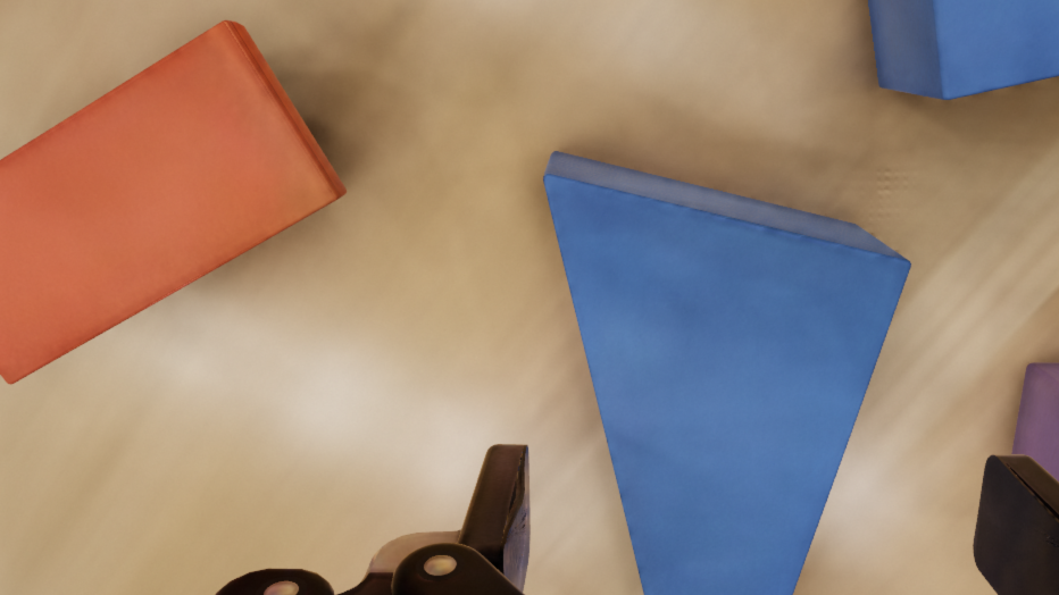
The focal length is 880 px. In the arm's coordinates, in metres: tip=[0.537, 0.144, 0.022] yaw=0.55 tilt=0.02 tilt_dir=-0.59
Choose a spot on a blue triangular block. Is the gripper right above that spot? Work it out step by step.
Blue triangular block: pixel (697, 340)
Going straight down, the gripper lands at: (727, 433)
Error right in the picture ≈ -0.007 m
Error up in the picture ≈ 0.021 m
Picture right, in the arm's axes = (cos(yaw), sin(yaw)) = (cos(0.55), sin(0.55)) = (0.853, 0.523)
Picture up, in the arm's axes = (-sin(yaw), cos(yaw)) = (-0.523, 0.853)
Move = error right × picture right + error up × picture up = -0.007 × (0.853, 0.523) + 0.021 × (-0.523, 0.853) = (-0.017, 0.014) m
Goal = tip + move = (0.537, 0.144) + (-0.017, 0.014) = (0.520, 0.158) m
Length of the move = √((-0.017)² + 0.014²) = 0.022 m
Lined up (within 0.02 m)? 0.022 ≥ 0.02, so no
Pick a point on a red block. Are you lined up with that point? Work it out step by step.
Red block: pixel (107, 186)
Going straight down, the gripper lands at: (727, 433)
Error right in the picture ≈ -0.118 m
Error up in the picture ≈ 0.051 m
Picture right, in the arm's axes = (cos(yaw), sin(yaw)) = (cos(0.55), sin(0.55)) = (0.853, 0.523)
Picture up, in the arm's axes = (-sin(yaw), cos(yaw)) = (-0.523, 0.853)
Move = error right × picture right + error up × picture up = -0.118 × (0.853, 0.523) + 0.051 × (-0.523, 0.853) = (-0.127, -0.018) m
Goal = tip + move = (0.537, 0.144) + (-0.127, -0.018) = (0.410, 0.126) m
Length of the move = √((-0.127)² + (-0.018)²) = 0.128 m
Lined up (within 0.02 m)? 0.128 ≥ 0.02, so no
